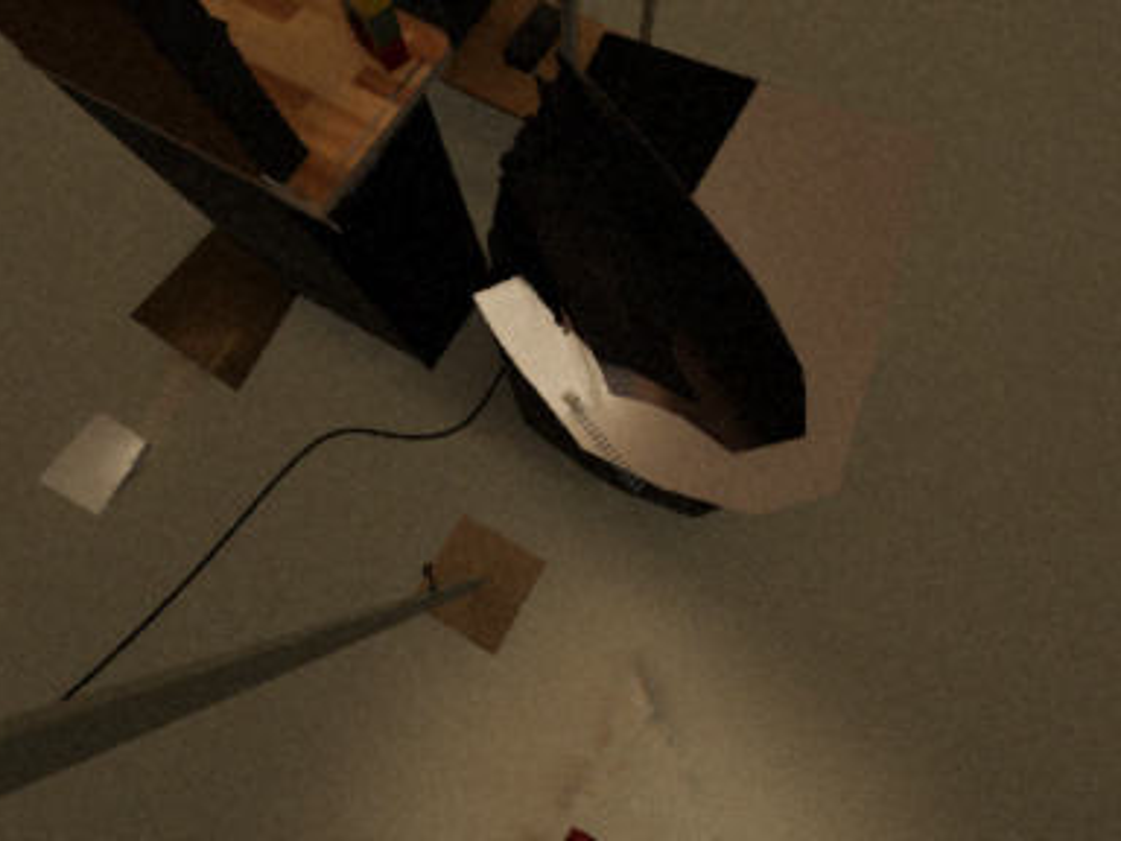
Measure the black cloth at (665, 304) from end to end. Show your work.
Actual size ≈ 41.2 cm
Endpoints: (514, 142), (791, 440)
Apparent size = sqrt((791 - 514)^2 + (440 - 142)^2) = 407 px
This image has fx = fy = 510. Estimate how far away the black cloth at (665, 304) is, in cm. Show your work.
Distance from the camera = focal length * actual size / apparent size = 510 * 41.2 / 407 = 51.6 cm
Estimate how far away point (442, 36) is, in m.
0.56
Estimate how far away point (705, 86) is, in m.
0.61
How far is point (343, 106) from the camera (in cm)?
53.1
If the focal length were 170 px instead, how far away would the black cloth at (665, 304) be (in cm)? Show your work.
Distance from the camera = focal length * actual size / apparent size = 170 * 41.2 / 407 = 17.2 cm
